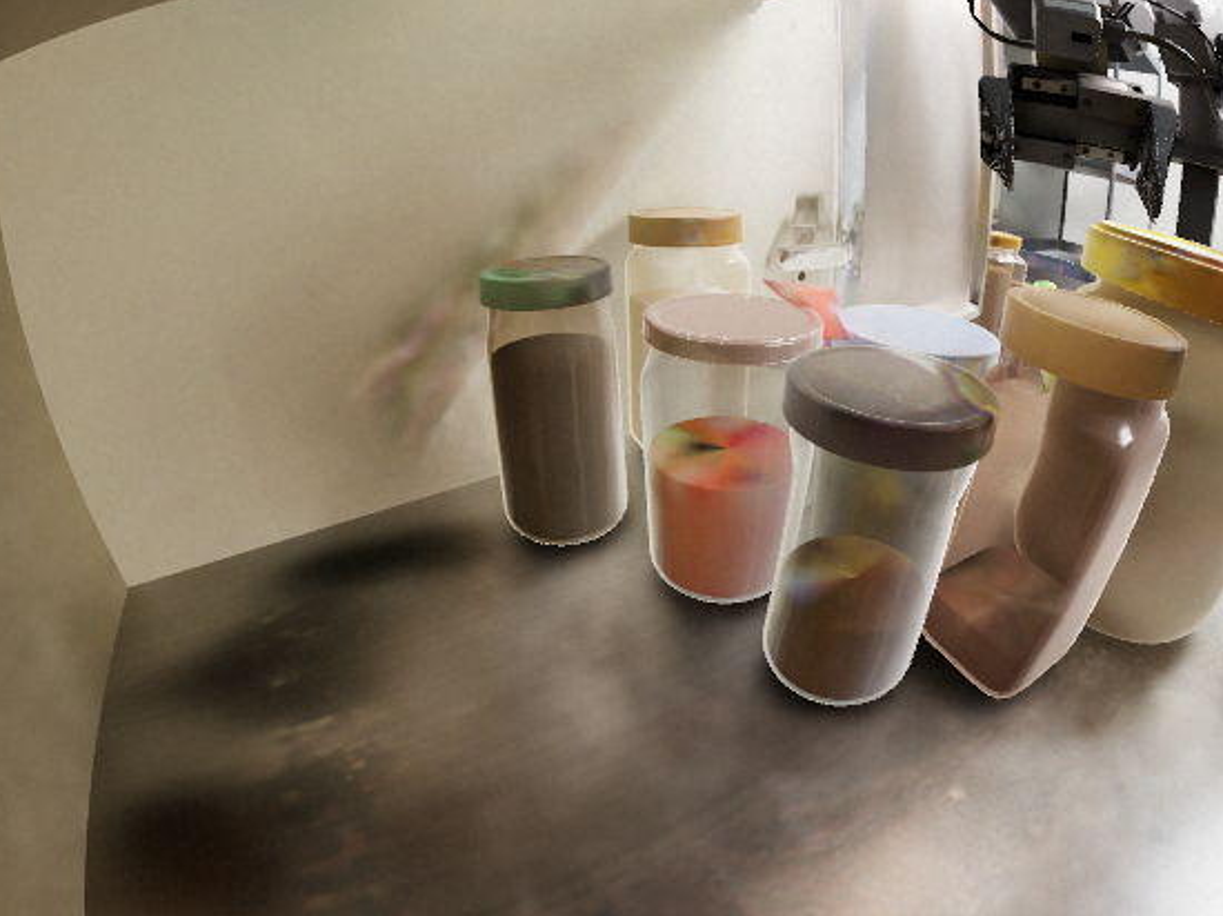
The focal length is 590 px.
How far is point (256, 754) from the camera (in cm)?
16.6
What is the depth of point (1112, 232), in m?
0.165
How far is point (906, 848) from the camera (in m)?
0.133
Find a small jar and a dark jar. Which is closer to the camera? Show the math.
Small jar: pixel (892, 503), depth: about 14.3 cm
Dark jar: pixel (557, 461), depth: about 25.6 cm
Comparison: 14.3 < 25.6
Closer to the camera: small jar
